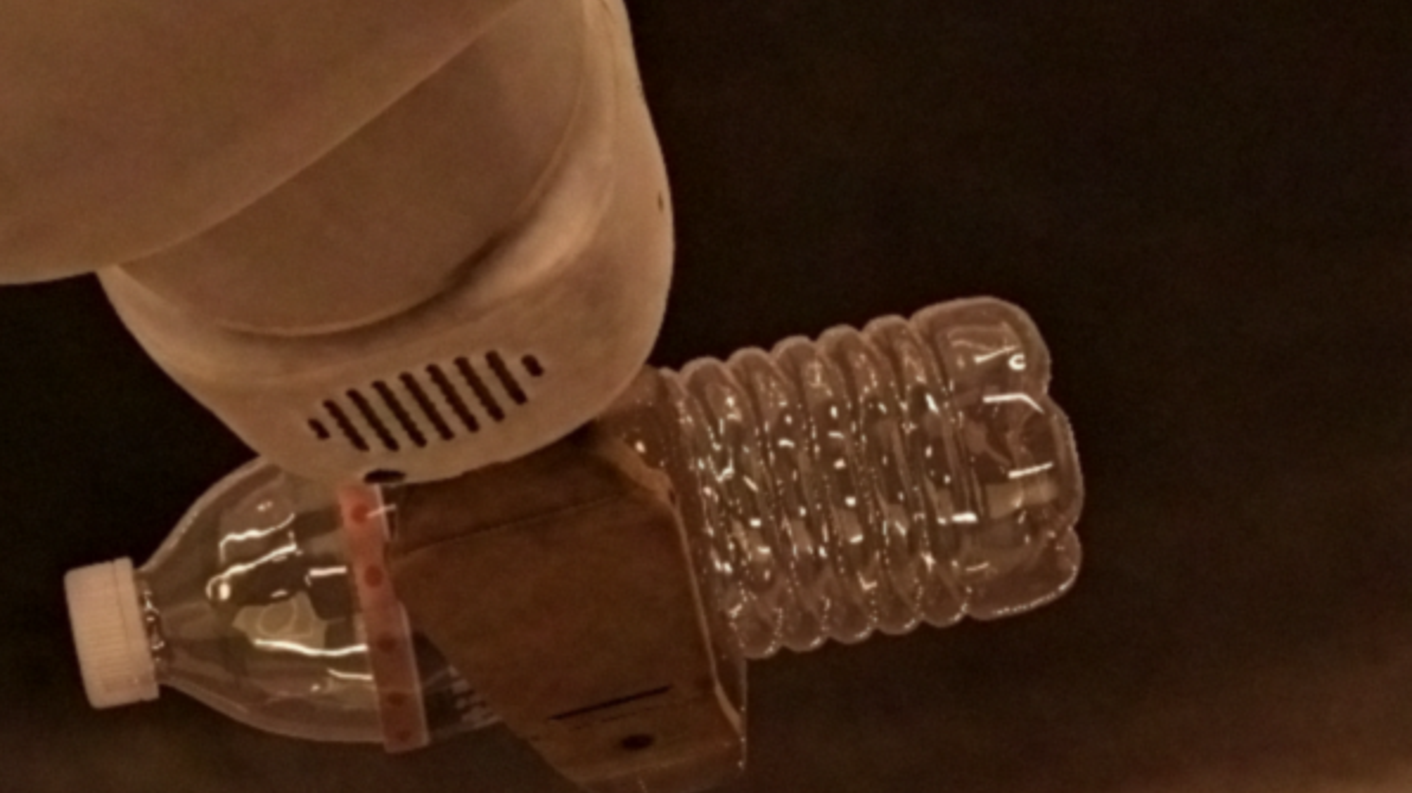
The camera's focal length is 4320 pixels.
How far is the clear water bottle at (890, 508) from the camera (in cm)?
85.6
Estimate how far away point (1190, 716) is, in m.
0.865
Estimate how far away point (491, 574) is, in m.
0.667
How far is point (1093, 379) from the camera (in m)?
0.915
